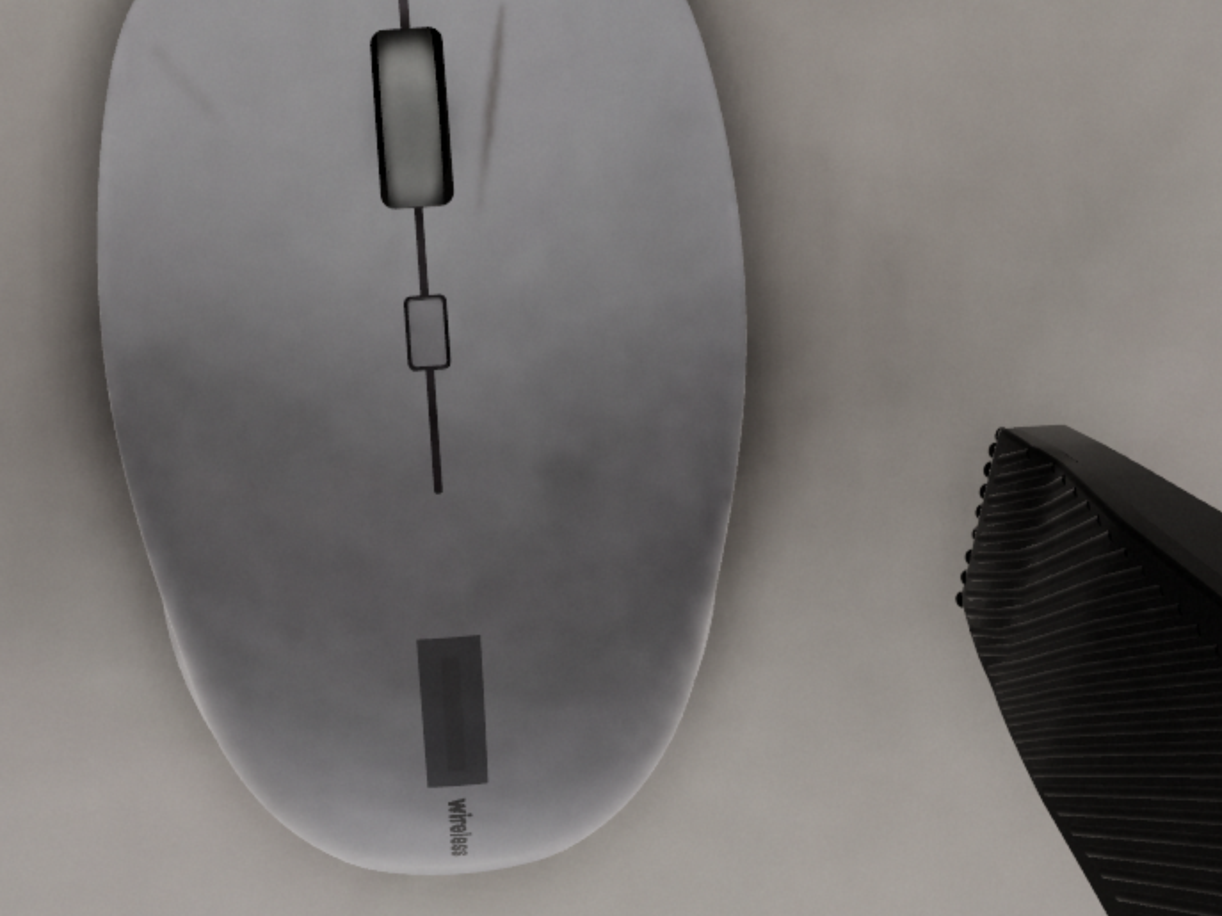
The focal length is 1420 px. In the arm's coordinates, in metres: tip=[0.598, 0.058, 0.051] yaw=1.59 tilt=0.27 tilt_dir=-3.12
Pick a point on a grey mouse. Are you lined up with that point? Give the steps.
Grey mouse: at (434, 171)
Spot straight below the gripper: (416, 437)
Error right in the picture ≈ 0.002 m
Error up in the picture ≈ 0.031 m
Picture right, in the arm's axes = (cos(yaw), sin(yaw)) = (cos(1.59), sin(1.59)) = (-0.019, 1.000)
Picture up, in the arm's axes = (-sin(yaw), cos(yaw)) = (-1.000, -0.019)
Move = error right * picture right + error up * picture up = 0.002 * (-0.019, 1.000) + 0.031 * (-1.000, -0.019) = (-0.031, 0.001) m
Target = tip + move = (0.598, 0.058) + (-0.031, 0.001) = (0.567, 0.059) m
Distance to move = sqrt((-0.031)^2 + 0.001^2) = 0.031 m
Lined up (within 0.02 m)? 0.031 >= 0.02, so no
